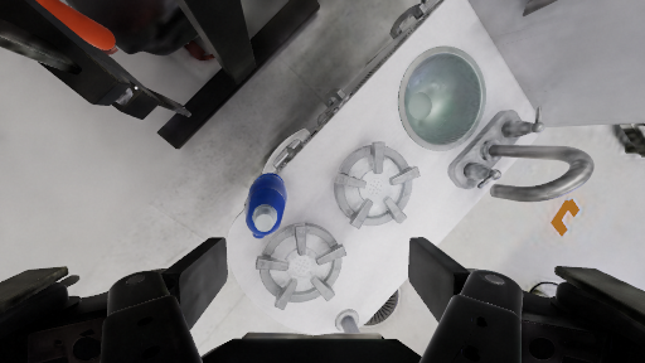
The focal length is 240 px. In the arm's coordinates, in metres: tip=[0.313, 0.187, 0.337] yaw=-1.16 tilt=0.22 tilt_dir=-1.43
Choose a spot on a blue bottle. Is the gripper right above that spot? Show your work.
Blue bottle: pixel (265, 192)
Spot straight below the gripper: (286, 178)
Error right in the image ≈ -0.029 m
Error up in the image ≈ -0.001 m
Image right, in the arm's axes = (cos(yaw), sin(yaw)) = (cos(-1.16), sin(-1.16)) = (0.399, -0.917)
Image up, in the arm's axes = (-sin(yaw), cos(yaw)) = (0.917, 0.399)
Move = error right × image right + error up × image up = -0.029 × (0.399, -0.917) + (-0.001) × (0.917, 0.399) = (-0.012, 0.026) m
Goal = tip + move = (0.313, 0.187) + (-0.012, 0.026) = (0.301, 0.213) m
Distance to move = √((-0.012)² + 0.026²) = 0.029 m
Lined up (within 0.02 m)? 0.029 ≥ 0.02, so no
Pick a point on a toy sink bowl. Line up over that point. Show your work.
Toy sink bowl: pixel (439, 106)
Spot straight below the gripper: (286, 178)
Error right in the image ≈ 0.296 m
Error up in the image ≈ 0.120 m
Image right, in the arm's axes = (cos(yaw), sin(yaw)) = (cos(-1.16), sin(-1.16)) = (0.399, -0.917)
Image up, in the arm's axes = (-sin(yaw), cos(yaw)) = (0.917, 0.399)
Move = error right × image right + error up × image up = 0.296 × (0.399, -0.917) + 0.120 × (0.917, 0.399) = (0.228, -0.224) m
Goal = tip + move = (0.313, 0.187) + (0.228, -0.224) = (0.541, -0.037) m
Distance to move = √(0.228² + (-0.224)²) = 0.320 m
Lined up before moving (within 0.02 m)? 0.320 ≥ 0.02, so no
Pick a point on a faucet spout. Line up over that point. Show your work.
Faucet spout: pixel (581, 167)
Spot straight below the gripper: (286, 178)
Error right in the image ≈ 0.316 m
Error up in the image ≈ 0.025 m
Image right, in the arm's axes = (cos(yaw), sin(yaw)) = (cos(-1.16), sin(-1.16)) = (0.399, -0.917)
Image up, in the arm's axes = (-sin(yaw), cos(yaw)) = (0.917, 0.399)
Move = error right × image right + error up × image up = 0.316 × (0.399, -0.917) + 0.025 × (0.917, 0.399) = (0.149, -0.280) m
Goal = tip + move = (0.313, 0.187) + (0.149, -0.280) = (0.462, -0.093) m
Distance to move = √(0.149² + (-0.280)²) = 0.317 m
Lined up before moving (within 0.02 m)? 0.317 ≥ 0.02, so no
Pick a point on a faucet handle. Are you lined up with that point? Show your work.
Faucet handle: pixel (475, 174)
Spot straight below the gripper: (286, 178)
Error right in the image ≈ 0.301 m
Error up in the image ≈ 0.001 m
Image right, in the arm's axes = (cos(yaw), sin(yaw)) = (cos(-1.16), sin(-1.16)) = (0.399, -0.917)
Image up, in the arm's axes = (-sin(yaw), cos(yaw)) = (0.917, 0.399)
Move = error right × image right + error up × image up = 0.301 × (0.399, -0.917) + 0.001 × (0.917, 0.399) = (0.121, -0.276) m
Goal = tip + move = (0.313, 0.187) + (0.121, -0.276) = (0.434, -0.089) m
Distance to move = √(0.121² + (-0.276)²) = 0.301 m
Lined up (within 0.02 m)? 0.301 ≥ 0.02, so no
